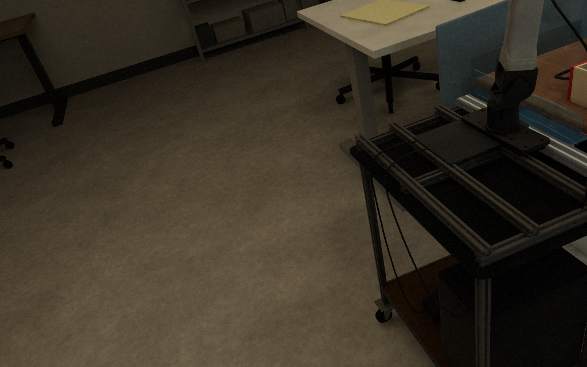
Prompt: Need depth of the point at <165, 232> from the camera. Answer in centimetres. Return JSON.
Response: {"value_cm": 221}

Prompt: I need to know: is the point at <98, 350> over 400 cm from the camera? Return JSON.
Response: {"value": false}

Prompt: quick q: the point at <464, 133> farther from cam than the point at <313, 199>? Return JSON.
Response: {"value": false}

